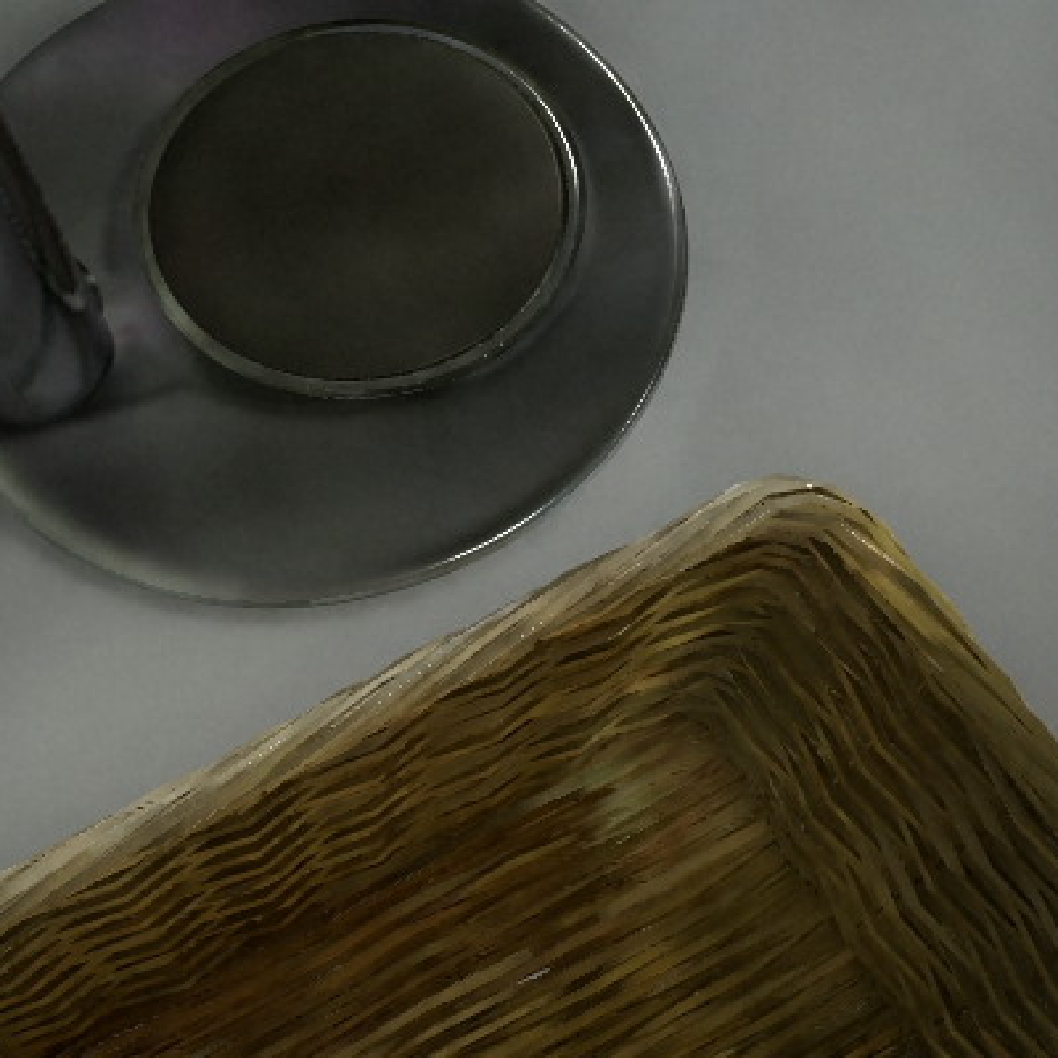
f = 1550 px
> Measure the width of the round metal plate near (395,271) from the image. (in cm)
Approximately 11.7 cm.
